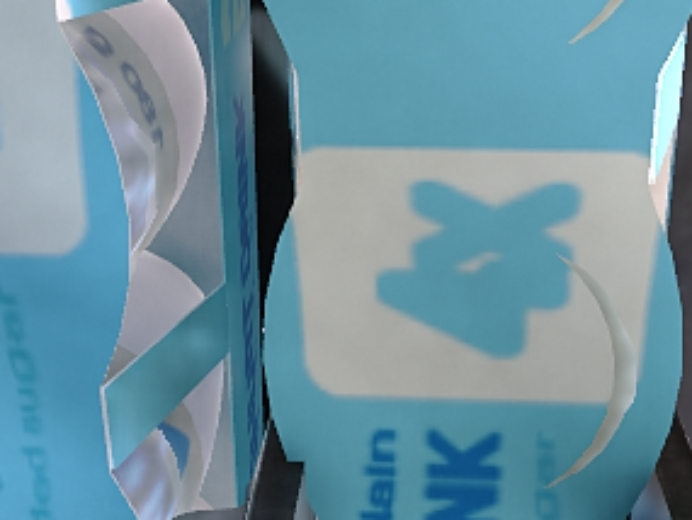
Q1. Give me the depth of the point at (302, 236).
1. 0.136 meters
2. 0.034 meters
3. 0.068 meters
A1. 1. 0.136 meters

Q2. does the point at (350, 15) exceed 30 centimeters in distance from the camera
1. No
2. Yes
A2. 1. No

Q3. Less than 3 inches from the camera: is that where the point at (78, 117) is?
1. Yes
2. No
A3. 2. No

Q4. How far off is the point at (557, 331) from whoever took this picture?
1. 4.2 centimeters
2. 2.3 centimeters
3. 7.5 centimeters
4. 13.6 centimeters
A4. 4. 13.6 centimeters

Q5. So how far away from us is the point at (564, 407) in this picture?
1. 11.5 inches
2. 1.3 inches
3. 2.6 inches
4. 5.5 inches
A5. 4. 5.5 inches

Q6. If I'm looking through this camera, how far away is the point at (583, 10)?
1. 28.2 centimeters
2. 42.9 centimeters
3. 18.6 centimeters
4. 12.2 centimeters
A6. 4. 12.2 centimeters

